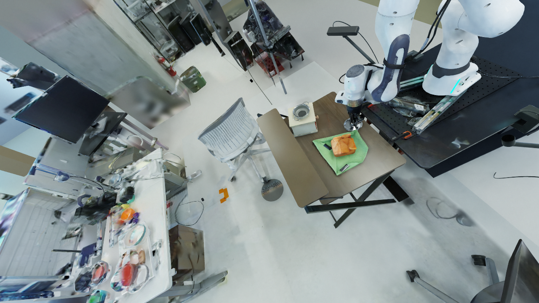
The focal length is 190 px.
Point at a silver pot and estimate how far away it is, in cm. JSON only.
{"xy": [303, 112], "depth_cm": 109.4}
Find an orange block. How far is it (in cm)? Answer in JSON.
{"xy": [340, 142], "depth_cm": 96.1}
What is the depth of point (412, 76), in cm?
108.2
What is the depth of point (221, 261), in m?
1.64
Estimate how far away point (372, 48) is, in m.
2.33
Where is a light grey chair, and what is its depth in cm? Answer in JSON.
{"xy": [236, 125], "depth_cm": 140.9}
